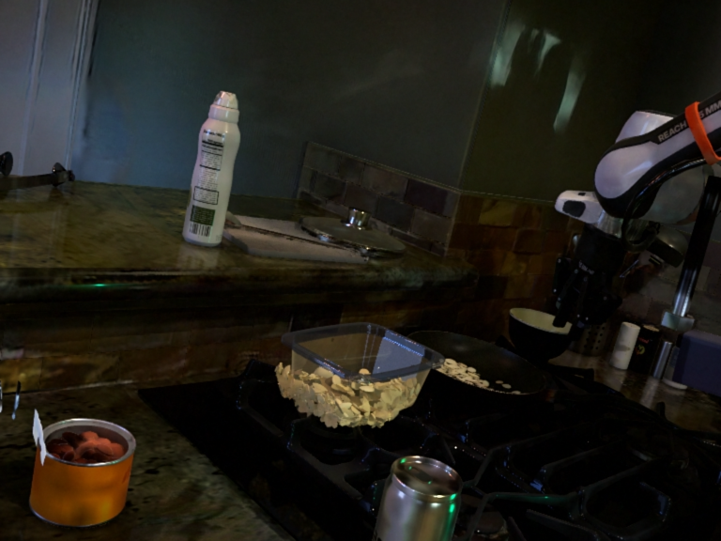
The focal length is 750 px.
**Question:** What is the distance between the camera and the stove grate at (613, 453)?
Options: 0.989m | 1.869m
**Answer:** 0.989m

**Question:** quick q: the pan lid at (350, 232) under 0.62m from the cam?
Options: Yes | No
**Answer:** No

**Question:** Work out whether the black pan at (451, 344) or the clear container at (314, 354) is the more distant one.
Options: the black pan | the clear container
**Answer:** the black pan

